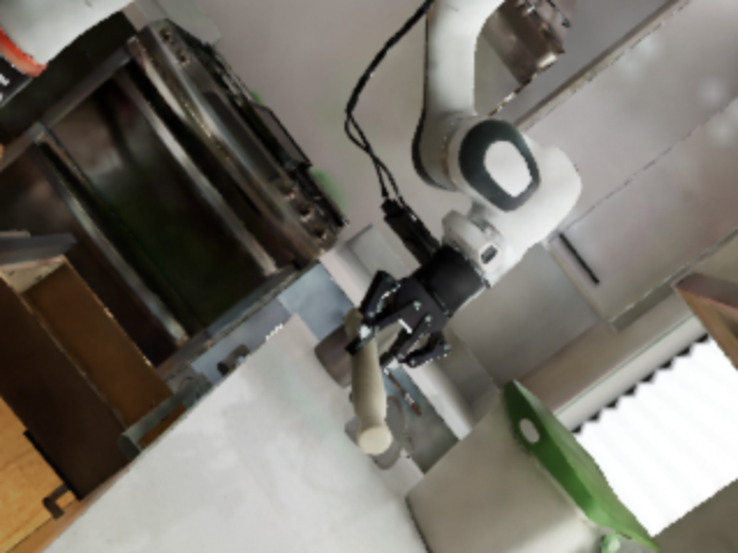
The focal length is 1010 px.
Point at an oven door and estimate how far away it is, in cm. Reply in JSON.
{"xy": [223, 255], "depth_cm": 266.4}
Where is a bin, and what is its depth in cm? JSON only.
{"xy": [484, 500], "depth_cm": 126.7}
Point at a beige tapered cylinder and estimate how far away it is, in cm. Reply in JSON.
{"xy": [362, 385], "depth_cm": 114.9}
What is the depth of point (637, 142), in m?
2.922
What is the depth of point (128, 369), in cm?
158.0
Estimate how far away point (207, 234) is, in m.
2.657
